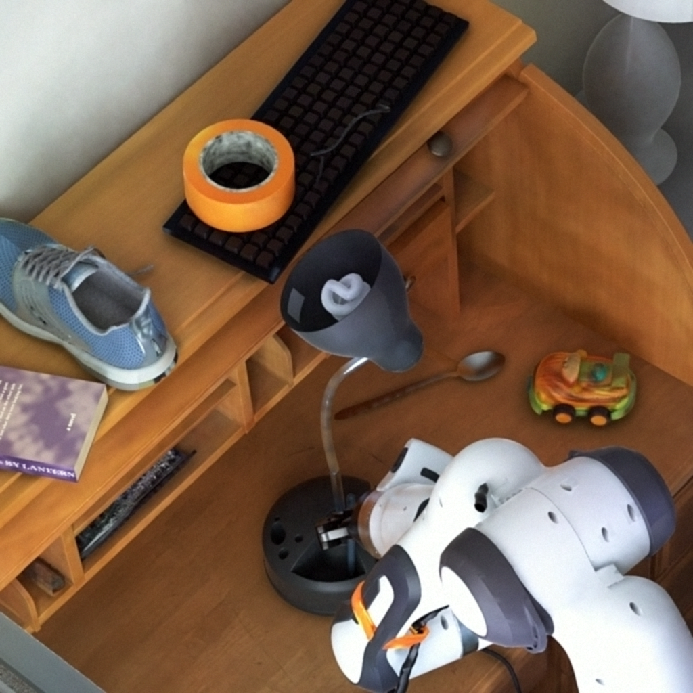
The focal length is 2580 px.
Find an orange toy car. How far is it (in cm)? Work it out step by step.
Position in the image: (587, 395)
Edges: (527, 383), (636, 391)
Size in the image = sqrt((636 - 527)^2 + (391 - 383)^2) = 109 px
Physical size ≈ 13.1 cm
Depth = focal length * physical size / size in the image = 2580 * 13.1 / 109 = 310.1 cm
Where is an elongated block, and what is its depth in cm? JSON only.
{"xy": [43, 576], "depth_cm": 282.1}
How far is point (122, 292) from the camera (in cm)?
266.7
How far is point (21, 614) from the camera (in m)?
2.796
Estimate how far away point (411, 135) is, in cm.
285.7
